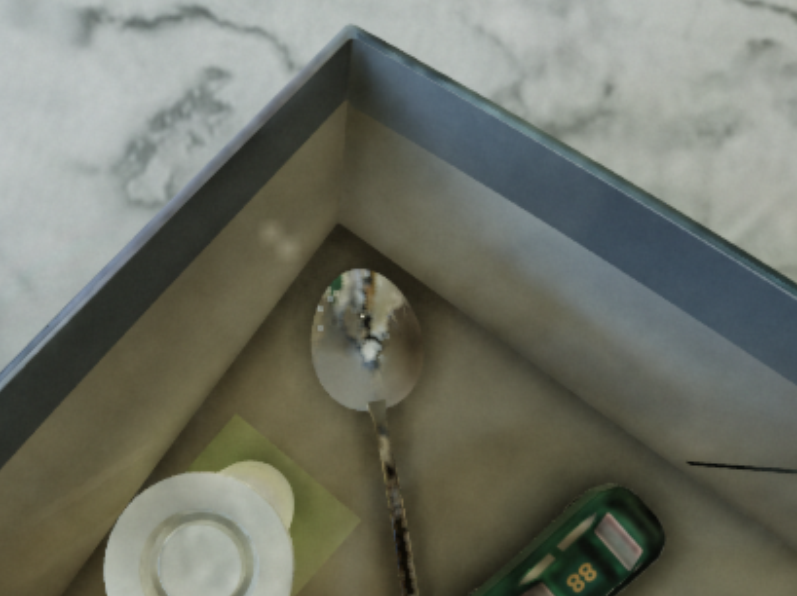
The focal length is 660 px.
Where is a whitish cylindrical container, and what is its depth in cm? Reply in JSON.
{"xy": [168, 558], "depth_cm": 12.0}
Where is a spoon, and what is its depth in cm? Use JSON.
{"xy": [388, 347], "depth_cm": 20.5}
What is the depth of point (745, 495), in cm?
19.0
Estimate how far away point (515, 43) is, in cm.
21.7
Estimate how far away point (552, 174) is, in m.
0.103
